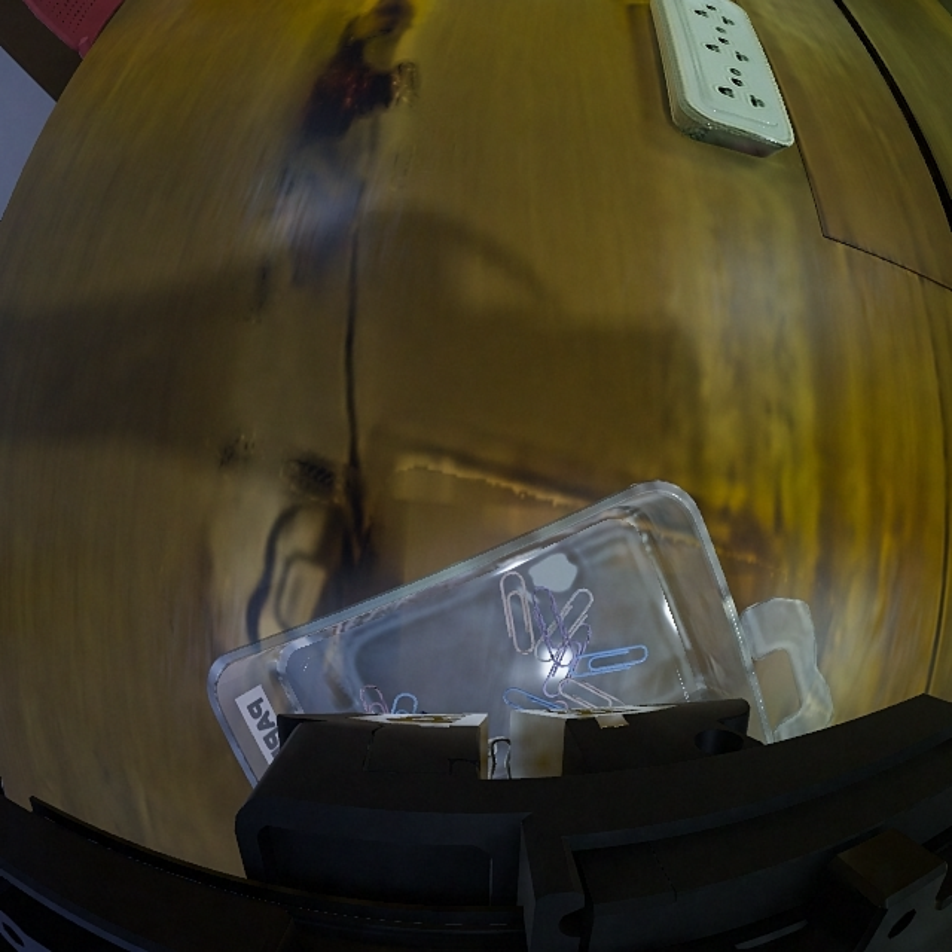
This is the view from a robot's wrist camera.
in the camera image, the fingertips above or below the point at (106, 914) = above
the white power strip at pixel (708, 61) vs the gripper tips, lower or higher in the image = higher
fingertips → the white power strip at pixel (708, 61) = 29.3 cm
